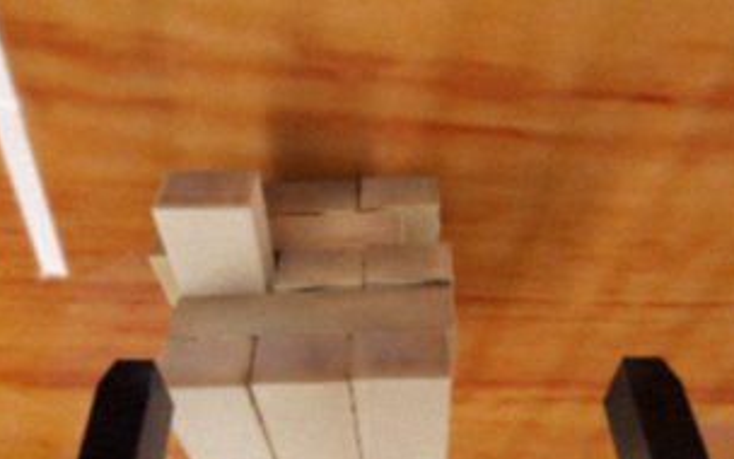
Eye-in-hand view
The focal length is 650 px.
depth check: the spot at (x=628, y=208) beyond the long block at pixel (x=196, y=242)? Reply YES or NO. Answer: YES
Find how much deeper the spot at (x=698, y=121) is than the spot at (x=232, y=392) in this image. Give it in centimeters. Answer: 3.1
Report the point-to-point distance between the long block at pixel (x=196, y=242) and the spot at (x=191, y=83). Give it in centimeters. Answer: 4.8
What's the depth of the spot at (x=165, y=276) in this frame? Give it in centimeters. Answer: 19.6
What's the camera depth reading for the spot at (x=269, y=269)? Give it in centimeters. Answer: 18.0
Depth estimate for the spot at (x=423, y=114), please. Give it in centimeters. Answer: 18.8
